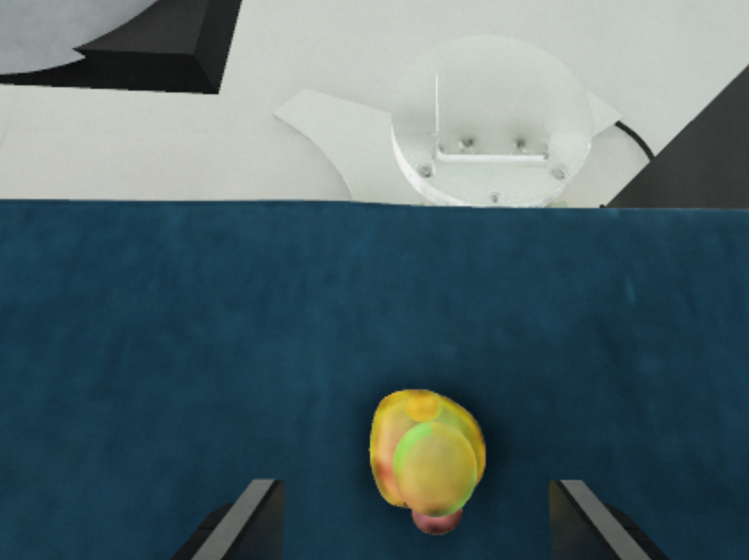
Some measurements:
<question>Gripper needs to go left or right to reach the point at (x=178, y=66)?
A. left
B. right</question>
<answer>A</answer>
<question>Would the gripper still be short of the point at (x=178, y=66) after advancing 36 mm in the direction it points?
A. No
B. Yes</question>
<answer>B</answer>
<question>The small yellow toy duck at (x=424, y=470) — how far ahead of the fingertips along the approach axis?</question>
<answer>10 mm</answer>
